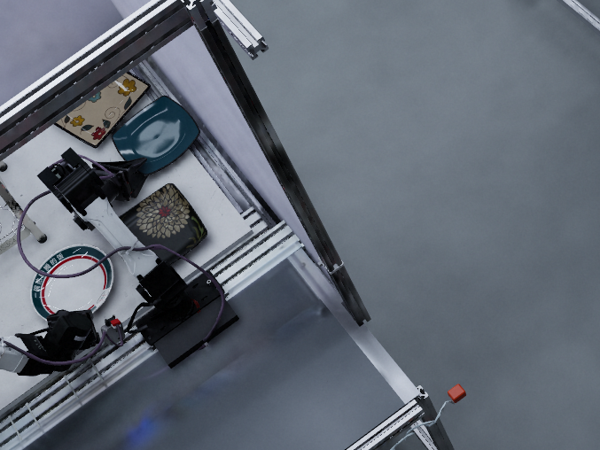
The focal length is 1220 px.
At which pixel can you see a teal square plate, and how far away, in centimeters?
[143,135], 293.2 centimeters

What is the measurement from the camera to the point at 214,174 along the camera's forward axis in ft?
9.319

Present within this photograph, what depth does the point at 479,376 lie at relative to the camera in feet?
10.625

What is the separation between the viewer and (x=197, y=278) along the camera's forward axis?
266.2 centimetres

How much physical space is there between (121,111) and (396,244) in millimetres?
951

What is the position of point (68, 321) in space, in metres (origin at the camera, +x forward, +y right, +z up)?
(2.483, -0.474, -0.199)

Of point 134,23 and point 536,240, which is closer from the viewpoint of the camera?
point 134,23

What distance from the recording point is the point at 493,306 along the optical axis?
131.13 inches

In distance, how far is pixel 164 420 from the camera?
253.7 cm

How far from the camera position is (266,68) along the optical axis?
3.980 metres

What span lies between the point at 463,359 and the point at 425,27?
1.162 m

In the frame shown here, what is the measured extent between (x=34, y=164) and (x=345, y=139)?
1103 mm

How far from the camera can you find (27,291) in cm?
280.1

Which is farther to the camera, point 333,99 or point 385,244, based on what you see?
point 333,99

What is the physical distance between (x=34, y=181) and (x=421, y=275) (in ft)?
3.700

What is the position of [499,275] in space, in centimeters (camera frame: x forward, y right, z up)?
(337.3, 55.2, -13.9)

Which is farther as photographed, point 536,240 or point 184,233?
point 536,240

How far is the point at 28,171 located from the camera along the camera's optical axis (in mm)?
2987
